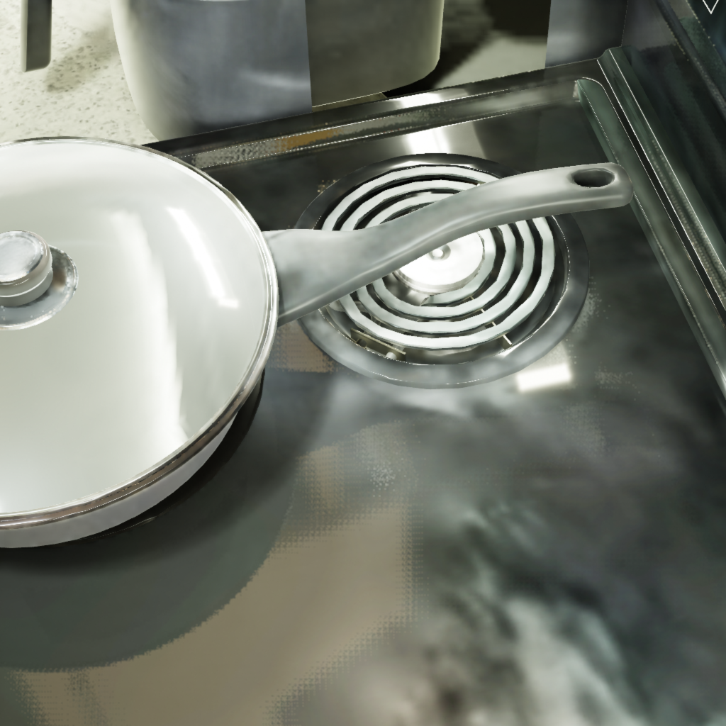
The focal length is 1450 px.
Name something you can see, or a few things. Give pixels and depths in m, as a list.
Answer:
- frying pan (320, 256): 0.808 m

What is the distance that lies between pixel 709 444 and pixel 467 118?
0.964 ft

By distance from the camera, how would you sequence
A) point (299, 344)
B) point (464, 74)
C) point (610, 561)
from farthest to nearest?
point (464, 74) → point (299, 344) → point (610, 561)

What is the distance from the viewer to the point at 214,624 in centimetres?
75.9

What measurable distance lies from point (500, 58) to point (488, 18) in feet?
0.156

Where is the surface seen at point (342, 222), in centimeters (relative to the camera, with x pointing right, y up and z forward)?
(-1.3, 9.0, 93.5)

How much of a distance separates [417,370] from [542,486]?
10.3 cm

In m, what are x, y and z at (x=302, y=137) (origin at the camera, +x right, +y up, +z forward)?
(-0.040, 0.149, 0.963)

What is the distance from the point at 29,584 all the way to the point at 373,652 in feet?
0.617

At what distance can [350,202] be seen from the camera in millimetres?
921

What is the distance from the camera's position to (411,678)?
2.419ft

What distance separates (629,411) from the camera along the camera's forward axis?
2.732ft

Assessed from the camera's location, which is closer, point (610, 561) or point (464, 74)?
point (610, 561)

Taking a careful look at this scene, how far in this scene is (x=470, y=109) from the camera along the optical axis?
978 millimetres

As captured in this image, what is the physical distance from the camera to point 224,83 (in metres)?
0.947

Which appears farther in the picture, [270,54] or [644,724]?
[270,54]

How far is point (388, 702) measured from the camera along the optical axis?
0.730 m

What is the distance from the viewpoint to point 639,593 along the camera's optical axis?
76.3 centimetres
